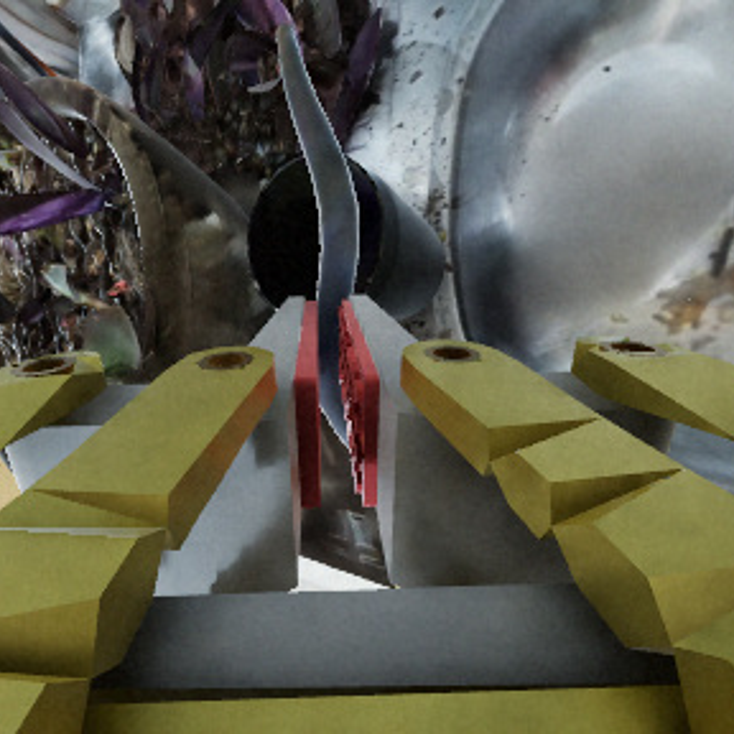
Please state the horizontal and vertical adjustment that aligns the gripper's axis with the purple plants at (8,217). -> 15.3cm left / 3.2cm up
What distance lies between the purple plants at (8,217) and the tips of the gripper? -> 19.0cm
